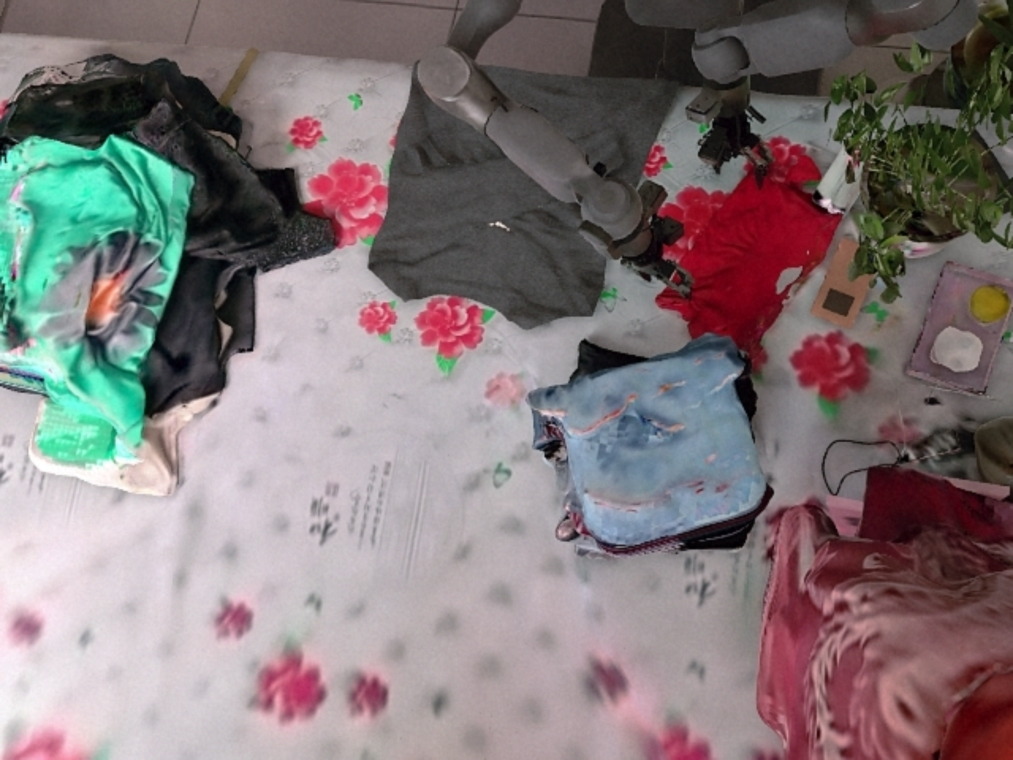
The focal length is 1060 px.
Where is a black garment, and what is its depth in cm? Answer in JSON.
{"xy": [228, 190], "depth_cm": 209.6}
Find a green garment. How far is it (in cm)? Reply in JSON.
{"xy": [57, 296], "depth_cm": 191.0}
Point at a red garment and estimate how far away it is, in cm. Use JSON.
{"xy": [747, 239], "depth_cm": 193.3}
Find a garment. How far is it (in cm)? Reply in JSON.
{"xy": [56, 439], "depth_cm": 204.5}
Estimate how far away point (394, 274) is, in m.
2.056
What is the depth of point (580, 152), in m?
1.653
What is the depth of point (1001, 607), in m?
1.284
